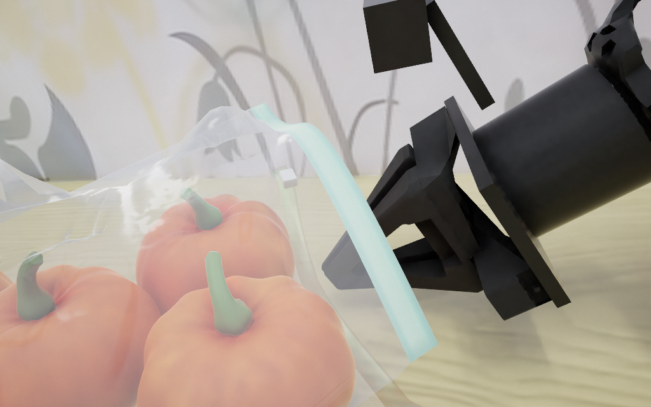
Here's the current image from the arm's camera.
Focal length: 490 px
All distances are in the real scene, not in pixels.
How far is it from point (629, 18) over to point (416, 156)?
99 millimeters
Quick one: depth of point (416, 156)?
231 millimeters
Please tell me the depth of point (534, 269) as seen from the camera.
188 millimeters
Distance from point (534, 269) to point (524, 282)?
11 millimeters
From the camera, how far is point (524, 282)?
197 millimeters
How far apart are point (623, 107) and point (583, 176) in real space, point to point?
29 millimeters
